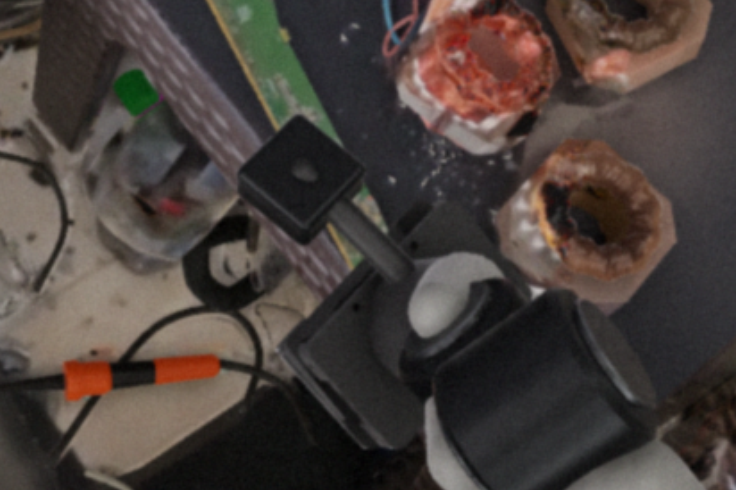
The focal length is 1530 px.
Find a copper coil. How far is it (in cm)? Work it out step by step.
Location: (463, 76)
Endpoints: (412, 26), (541, 108)
Span in pixels = √((541 − 412)² + (108 − 26)²) = 153 px
Physical span ≈ 9.4 cm
Depth = focal length × physical span / span in pixels = 1530 × 9.4 / 153 = 94.0 cm
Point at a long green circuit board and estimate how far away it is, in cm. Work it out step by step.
Location: (261, 49)
Endpoints: (248, 77), (294, 52)
Span in pixels = √((294 − 248)² + (77 − 52)²) = 52 px
Physical span ≈ 3.4 cm
Depth = focal length × physical span / span in pixels = 1530 × 3.4 / 52 = 100.0 cm
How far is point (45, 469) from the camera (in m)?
1.244
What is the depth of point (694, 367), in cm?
97.6
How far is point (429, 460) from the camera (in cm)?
54.6
